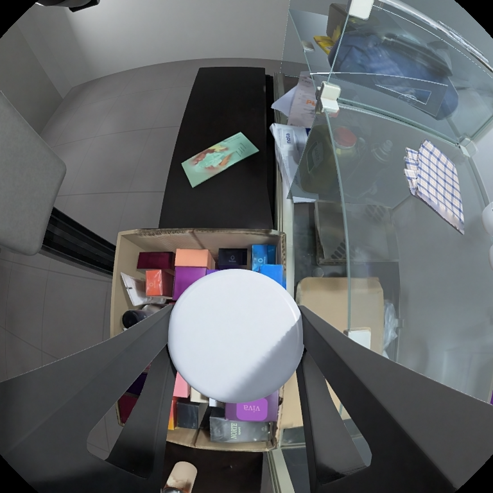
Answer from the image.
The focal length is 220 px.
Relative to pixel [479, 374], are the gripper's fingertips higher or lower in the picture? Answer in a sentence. The gripper's fingertips are higher in the picture.
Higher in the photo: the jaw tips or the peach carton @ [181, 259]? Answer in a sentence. The peach carton @ [181, 259] is higher in the photo.
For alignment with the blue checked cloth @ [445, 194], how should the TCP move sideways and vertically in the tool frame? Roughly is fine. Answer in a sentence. Move the gripper 26 centimeters right and 4 centimeters up.
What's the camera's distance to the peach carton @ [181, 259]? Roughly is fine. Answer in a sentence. I'd estimate 37 centimeters.
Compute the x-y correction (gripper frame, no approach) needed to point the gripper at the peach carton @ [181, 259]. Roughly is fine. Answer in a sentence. Aligning the claw with the peach carton @ [181, 259] in the tool frame takes 11 centimeters left and 11 centimeters down.
